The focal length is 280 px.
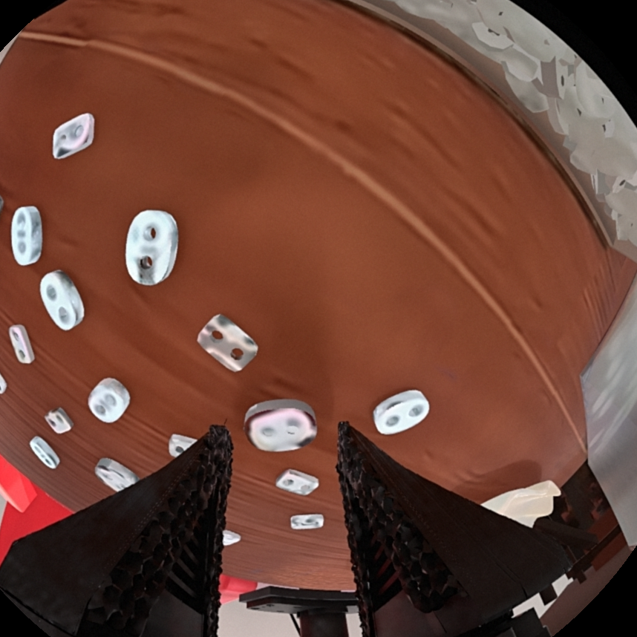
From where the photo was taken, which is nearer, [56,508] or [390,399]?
[390,399]

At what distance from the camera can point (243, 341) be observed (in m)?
0.083

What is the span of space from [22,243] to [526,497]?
34.6 cm

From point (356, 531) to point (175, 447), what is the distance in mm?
80

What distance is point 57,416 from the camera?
0.085 m

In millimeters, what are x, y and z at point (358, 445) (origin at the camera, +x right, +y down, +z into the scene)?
(11, 35, 70)

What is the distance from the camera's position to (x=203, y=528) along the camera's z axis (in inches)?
2.36

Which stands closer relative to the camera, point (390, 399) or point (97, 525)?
point (97, 525)

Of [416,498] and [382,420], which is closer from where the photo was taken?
[416,498]

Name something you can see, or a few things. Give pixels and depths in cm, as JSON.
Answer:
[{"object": "white rectangular block", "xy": [296, 479], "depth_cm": 10.9}, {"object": "small white oval component", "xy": [106, 409], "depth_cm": 8.4}]

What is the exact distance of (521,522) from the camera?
17.2 centimetres

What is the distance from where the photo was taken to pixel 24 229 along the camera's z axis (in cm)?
5.5

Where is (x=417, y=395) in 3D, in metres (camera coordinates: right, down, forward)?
(0.038, 0.029, 0.099)

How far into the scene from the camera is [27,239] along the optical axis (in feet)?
0.187

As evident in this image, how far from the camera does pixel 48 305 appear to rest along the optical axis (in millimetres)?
67

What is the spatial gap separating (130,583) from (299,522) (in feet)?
0.427

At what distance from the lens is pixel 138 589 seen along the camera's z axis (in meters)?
0.020
